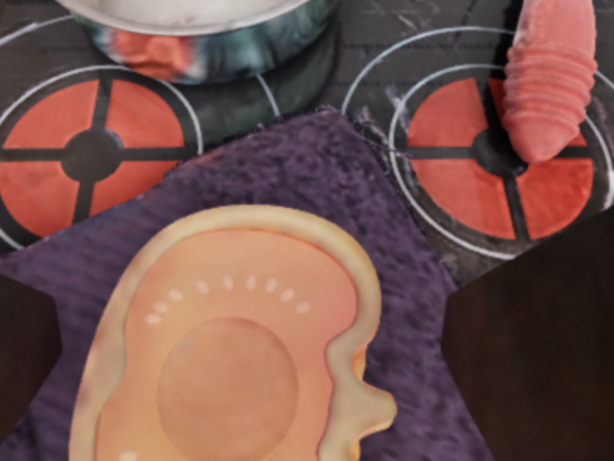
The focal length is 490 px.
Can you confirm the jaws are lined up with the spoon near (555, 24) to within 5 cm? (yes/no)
no
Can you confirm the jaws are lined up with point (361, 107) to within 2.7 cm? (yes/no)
no
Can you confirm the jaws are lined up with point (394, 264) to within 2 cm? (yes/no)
no
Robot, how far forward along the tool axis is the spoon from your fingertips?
about 7 cm
